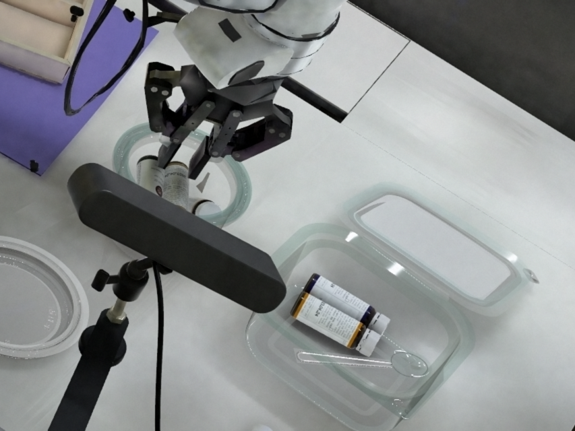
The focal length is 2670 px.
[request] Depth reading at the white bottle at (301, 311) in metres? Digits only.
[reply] 2.28
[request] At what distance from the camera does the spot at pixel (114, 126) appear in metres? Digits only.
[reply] 2.39
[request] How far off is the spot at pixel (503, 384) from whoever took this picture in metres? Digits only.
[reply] 2.33
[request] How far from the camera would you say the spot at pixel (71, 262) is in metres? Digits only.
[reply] 2.25
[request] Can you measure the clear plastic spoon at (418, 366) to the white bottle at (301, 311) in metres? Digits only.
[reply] 0.11
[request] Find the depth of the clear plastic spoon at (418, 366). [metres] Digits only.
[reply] 2.30
